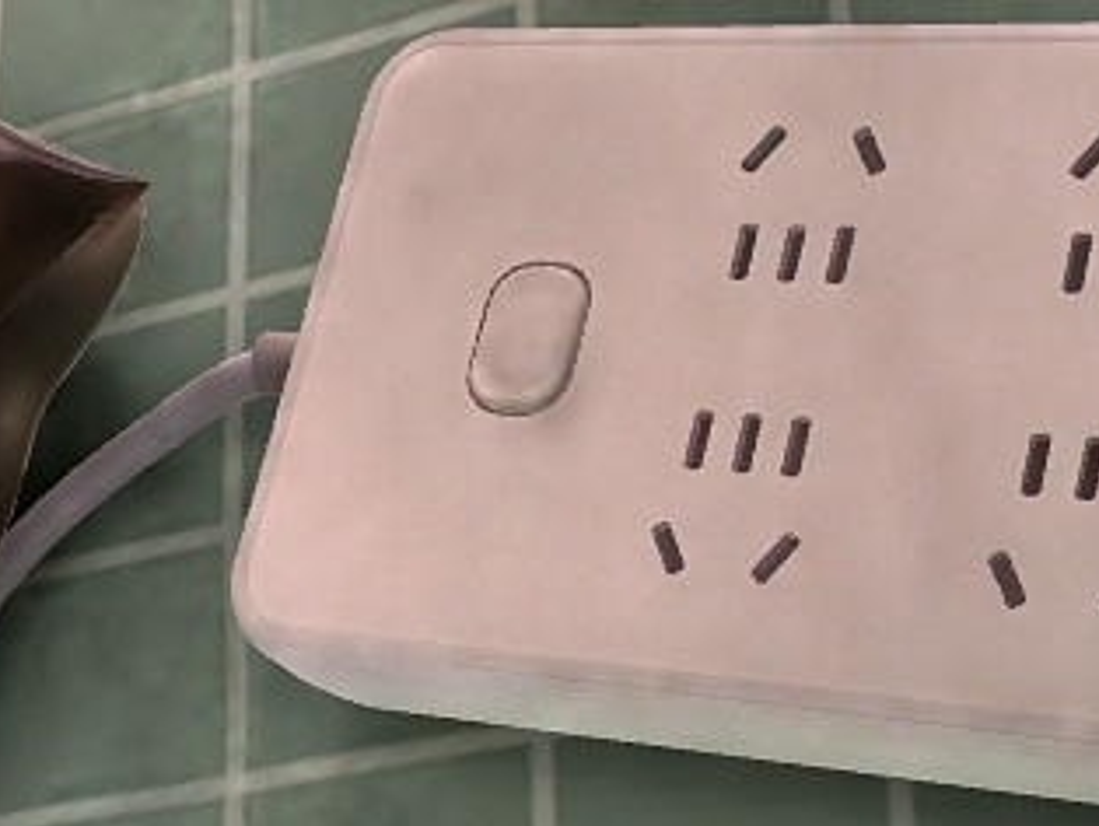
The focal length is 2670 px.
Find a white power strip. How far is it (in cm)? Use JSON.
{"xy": [600, 442], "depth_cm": 32.9}
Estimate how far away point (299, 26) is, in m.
0.415
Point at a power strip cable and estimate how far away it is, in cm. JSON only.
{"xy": [194, 400], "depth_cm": 38.5}
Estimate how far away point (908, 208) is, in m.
0.321
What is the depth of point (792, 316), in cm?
32.3
